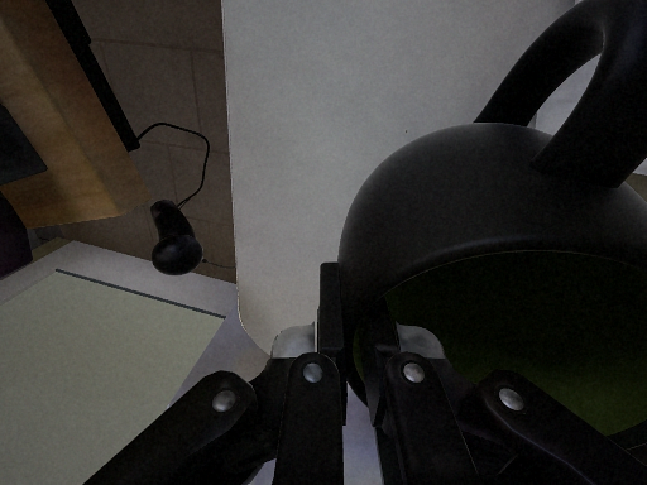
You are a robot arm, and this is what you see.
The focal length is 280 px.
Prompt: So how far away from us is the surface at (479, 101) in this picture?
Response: approx. 16.2 cm

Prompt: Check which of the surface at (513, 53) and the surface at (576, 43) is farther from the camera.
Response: the surface at (513, 53)

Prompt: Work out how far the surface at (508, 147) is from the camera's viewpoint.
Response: approx. 7.9 cm

